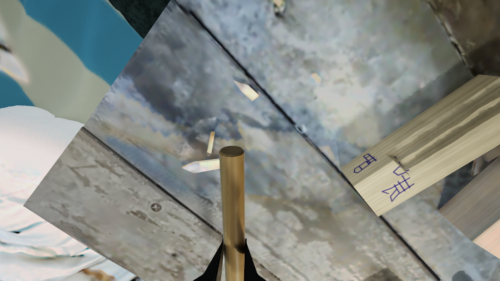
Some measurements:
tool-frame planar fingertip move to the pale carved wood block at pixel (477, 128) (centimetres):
14 to the right, 6 up
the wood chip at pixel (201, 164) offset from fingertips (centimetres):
3 to the left, 3 up, 4 forward
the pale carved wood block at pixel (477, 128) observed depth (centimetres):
13
